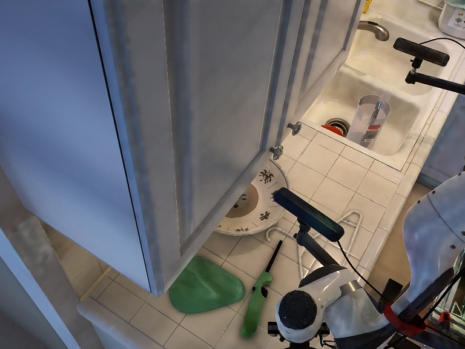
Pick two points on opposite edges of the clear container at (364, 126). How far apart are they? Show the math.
Actual size ≈ 11.7 cm
Edge pixels: (356, 109), (384, 122)
Apparent size = √((384 − 356)² + (122 − 109)²) = 31 px
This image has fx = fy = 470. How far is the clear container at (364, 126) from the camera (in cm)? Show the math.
Distance from the camera = focal length × actual size ÷ apparent size = 470 × 11.7 ÷ 31 = 177.4 cm
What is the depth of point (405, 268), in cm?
243.1
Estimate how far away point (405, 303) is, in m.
0.820
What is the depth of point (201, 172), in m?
0.670
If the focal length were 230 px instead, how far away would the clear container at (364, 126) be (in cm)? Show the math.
Distance from the camera = focal length × actual size ÷ apparent size = 230 × 11.7 ÷ 31 = 86.8 cm
